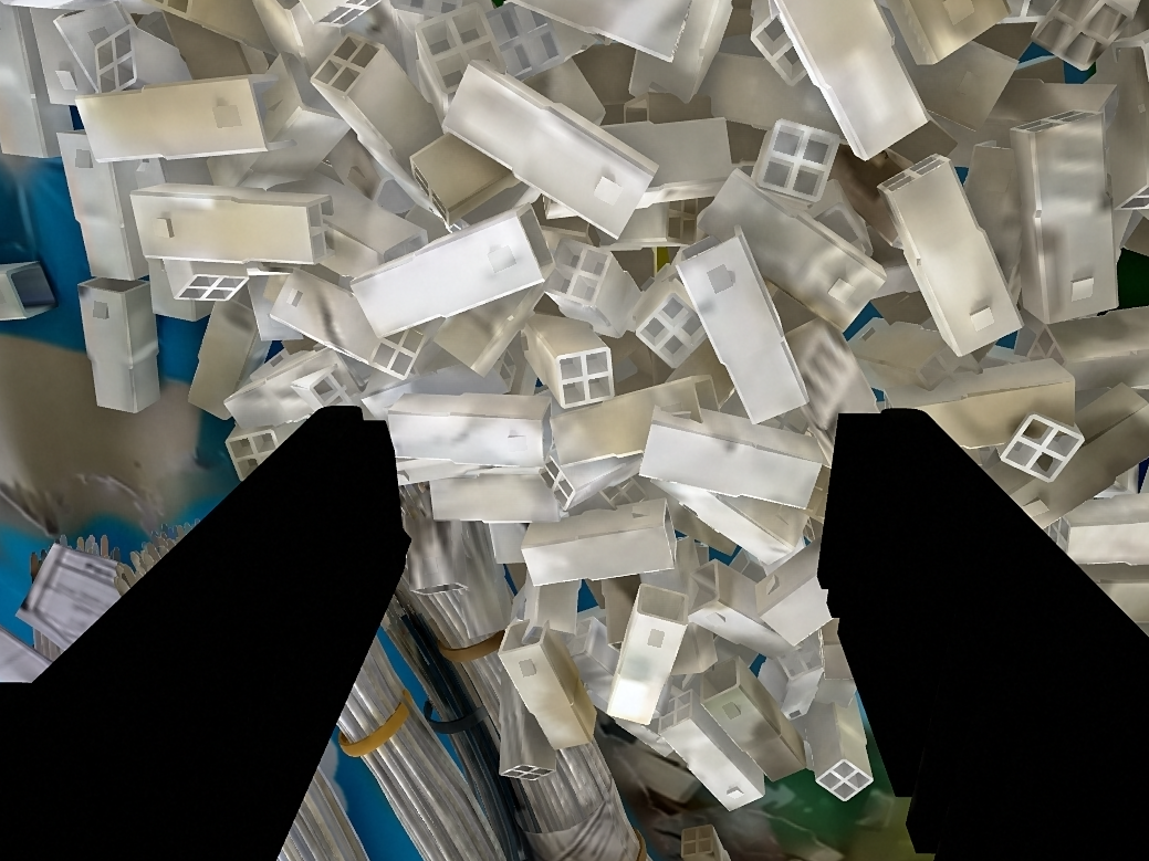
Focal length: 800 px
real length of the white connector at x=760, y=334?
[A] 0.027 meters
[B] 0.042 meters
[A] 0.027 meters
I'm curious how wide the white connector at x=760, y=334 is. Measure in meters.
0.011 meters
